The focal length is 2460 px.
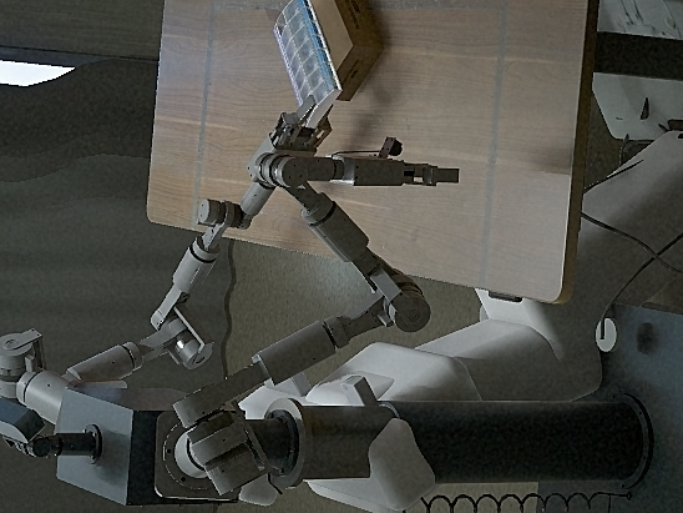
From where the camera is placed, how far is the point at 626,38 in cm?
400.9

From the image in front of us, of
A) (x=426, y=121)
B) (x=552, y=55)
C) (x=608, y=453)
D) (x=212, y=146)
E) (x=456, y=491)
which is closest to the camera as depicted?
(x=552, y=55)

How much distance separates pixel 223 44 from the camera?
4.971 meters

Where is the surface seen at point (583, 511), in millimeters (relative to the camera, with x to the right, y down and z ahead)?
(484, 508, 4903)

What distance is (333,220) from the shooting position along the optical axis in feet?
12.633

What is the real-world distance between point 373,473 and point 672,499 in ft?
2.041

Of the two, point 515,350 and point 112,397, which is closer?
point 112,397

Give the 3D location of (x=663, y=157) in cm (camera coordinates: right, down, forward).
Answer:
(65.5, -20.0, 498.8)

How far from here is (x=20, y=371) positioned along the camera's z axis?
449.1cm

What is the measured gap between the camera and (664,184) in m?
4.897

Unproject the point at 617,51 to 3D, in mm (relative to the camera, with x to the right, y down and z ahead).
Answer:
(451, -334, 4002)

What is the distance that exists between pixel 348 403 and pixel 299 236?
341 mm

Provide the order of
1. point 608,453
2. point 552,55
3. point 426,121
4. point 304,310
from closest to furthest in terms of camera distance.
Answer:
point 552,55 → point 426,121 → point 608,453 → point 304,310

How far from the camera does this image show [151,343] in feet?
15.453

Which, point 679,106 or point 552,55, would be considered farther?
point 679,106

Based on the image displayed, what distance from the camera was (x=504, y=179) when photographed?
4122 millimetres

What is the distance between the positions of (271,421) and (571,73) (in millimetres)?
866

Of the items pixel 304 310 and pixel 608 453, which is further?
pixel 304 310

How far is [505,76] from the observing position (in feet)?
13.549

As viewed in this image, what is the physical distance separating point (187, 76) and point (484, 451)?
109.2 centimetres

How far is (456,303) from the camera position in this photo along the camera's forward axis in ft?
18.898

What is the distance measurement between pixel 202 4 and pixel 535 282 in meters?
1.311

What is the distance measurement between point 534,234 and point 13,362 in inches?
40.93
